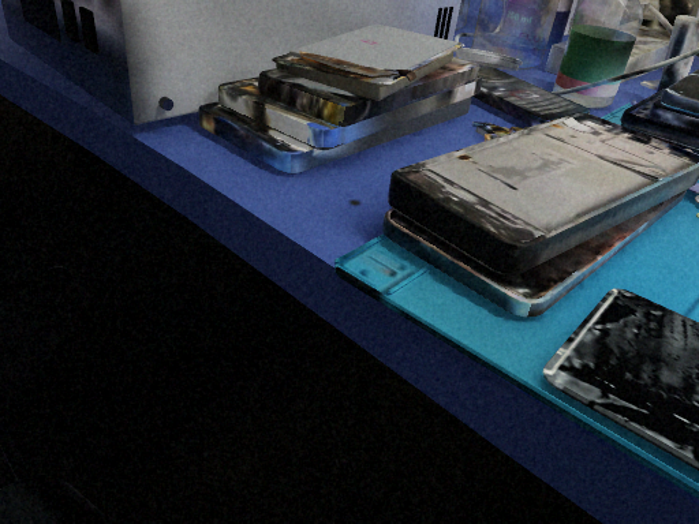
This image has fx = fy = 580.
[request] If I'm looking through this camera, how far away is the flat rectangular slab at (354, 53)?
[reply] about 32.2 centimetres
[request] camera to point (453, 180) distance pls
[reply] about 25.7 centimetres
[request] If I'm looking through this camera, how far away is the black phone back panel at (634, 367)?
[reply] about 19.5 centimetres
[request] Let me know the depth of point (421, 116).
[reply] about 36.1 centimetres
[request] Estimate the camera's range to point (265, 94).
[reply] about 32.4 centimetres
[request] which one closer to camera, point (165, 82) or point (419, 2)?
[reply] point (165, 82)
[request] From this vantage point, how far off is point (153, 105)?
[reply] about 31.9 centimetres
